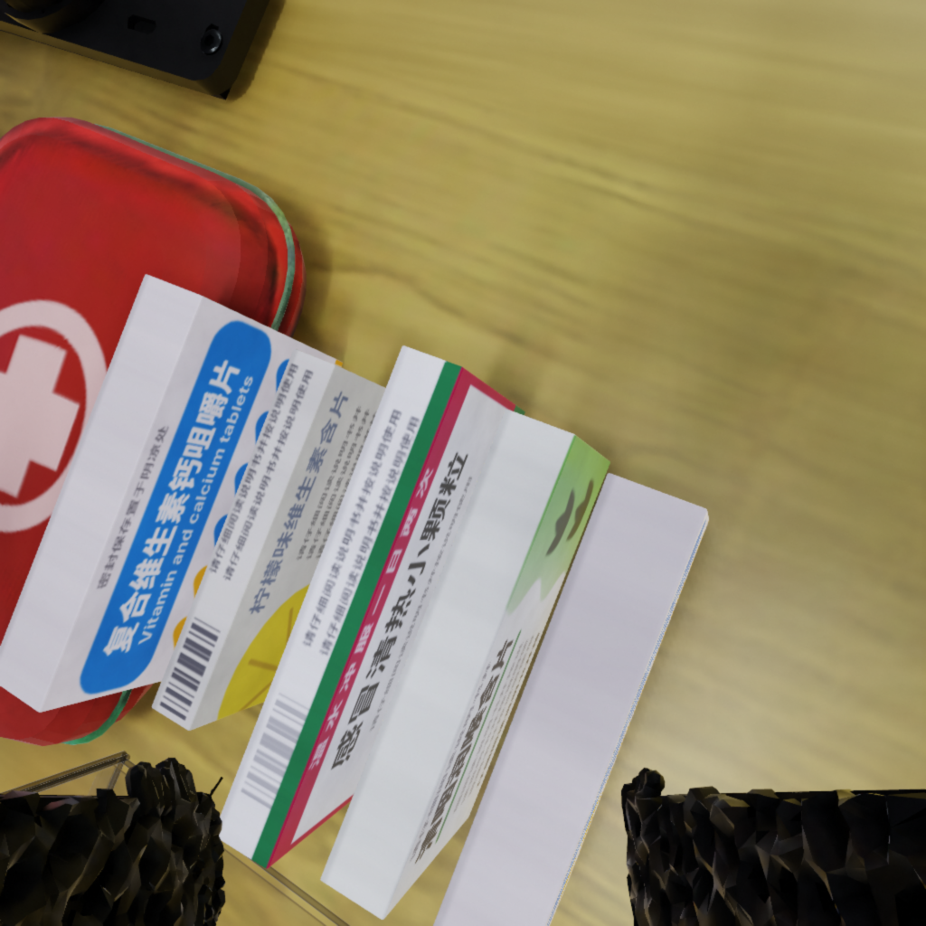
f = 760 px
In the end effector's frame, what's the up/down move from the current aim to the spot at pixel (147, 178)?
143 mm up

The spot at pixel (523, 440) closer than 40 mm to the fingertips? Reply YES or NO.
NO

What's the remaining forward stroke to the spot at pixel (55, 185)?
172 mm

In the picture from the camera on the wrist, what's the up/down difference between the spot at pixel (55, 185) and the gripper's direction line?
145 mm up

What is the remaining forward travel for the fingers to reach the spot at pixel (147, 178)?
161 mm

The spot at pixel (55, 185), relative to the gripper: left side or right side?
left

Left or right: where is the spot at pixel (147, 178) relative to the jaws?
left

